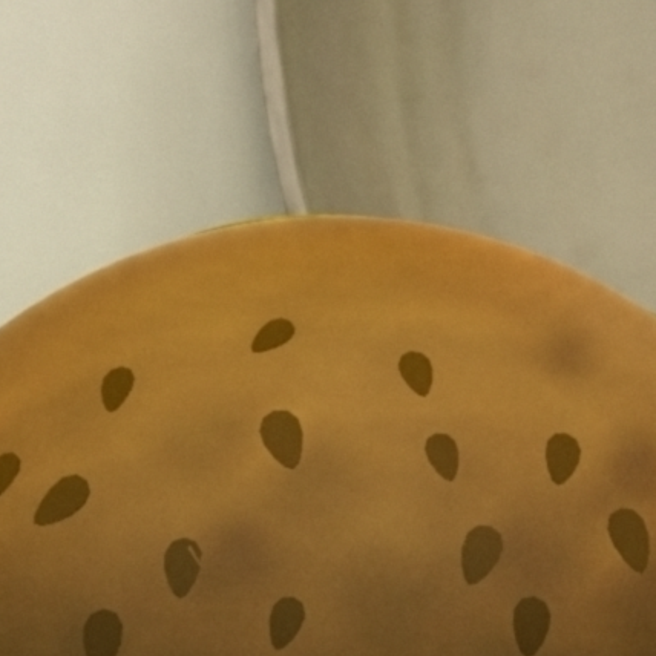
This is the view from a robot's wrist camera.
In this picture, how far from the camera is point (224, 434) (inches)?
About 3.3 in.

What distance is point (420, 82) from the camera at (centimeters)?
About 19.9 cm.

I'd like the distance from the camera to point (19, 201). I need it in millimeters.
About 208 mm.

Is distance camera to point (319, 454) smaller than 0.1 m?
Yes.

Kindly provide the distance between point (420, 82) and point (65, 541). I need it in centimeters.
About 12.6 cm.

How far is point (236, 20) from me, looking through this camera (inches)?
About 8.3 in.

